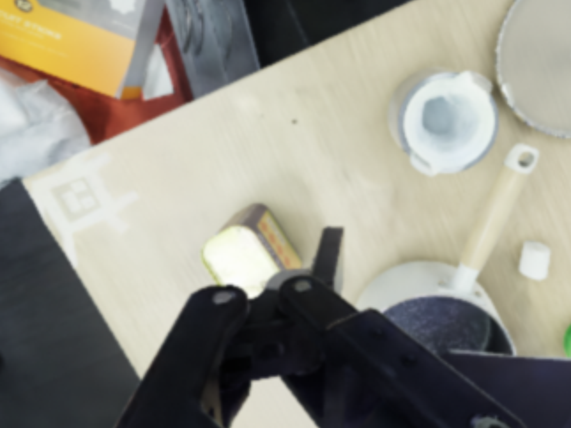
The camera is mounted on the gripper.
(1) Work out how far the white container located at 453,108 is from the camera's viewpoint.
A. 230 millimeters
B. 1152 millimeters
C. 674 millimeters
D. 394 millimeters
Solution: D
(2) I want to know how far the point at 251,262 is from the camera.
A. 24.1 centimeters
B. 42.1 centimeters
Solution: B
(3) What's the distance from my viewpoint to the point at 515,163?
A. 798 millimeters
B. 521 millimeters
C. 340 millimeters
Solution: C
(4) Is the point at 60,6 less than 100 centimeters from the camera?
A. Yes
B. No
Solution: A
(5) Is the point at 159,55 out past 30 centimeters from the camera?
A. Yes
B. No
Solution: A
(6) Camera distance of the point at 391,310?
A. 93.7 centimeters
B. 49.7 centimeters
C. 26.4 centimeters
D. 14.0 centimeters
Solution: B
